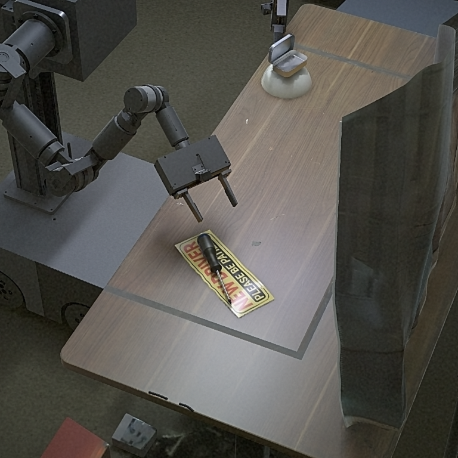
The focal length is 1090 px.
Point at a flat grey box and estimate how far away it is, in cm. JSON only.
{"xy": [282, 48], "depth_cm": 298.5}
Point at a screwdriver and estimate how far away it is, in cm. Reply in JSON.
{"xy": [210, 255], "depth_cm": 254.4}
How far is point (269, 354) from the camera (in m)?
2.38
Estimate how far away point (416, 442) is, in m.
3.25
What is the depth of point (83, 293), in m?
3.28
